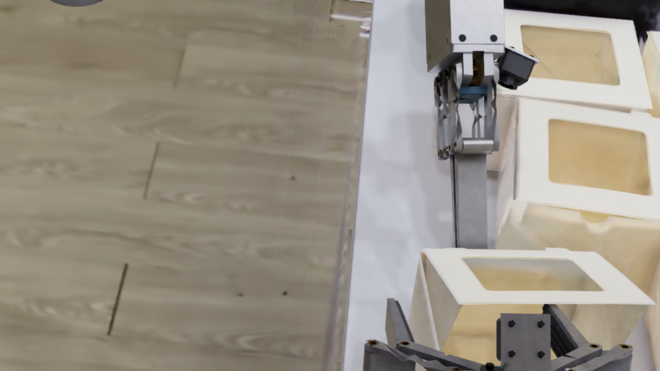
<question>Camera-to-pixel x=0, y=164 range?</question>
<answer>Roughly 240 cm.</answer>
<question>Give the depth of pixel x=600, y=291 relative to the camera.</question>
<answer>Its depth is about 87 cm.</answer>
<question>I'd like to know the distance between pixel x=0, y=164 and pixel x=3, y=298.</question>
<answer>Roughly 33 cm in a straight line.</answer>
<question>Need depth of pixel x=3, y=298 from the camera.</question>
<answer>I'd estimate 216 cm.</answer>
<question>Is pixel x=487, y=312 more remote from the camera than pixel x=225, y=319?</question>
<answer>No</answer>
